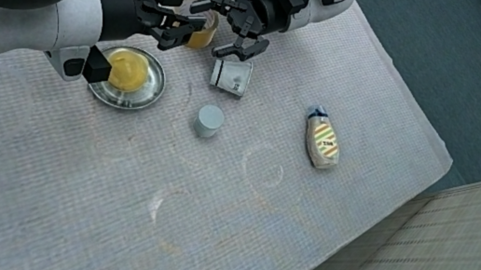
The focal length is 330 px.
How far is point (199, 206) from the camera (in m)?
0.58
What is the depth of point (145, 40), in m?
0.67
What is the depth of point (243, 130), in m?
0.68
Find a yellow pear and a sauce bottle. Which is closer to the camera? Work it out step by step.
Yellow pear: at (123, 69), depth ≈ 55.3 cm
Sauce bottle: at (324, 150), depth ≈ 70.2 cm
Compare the depths: 55.3 < 70.2
Answer: yellow pear
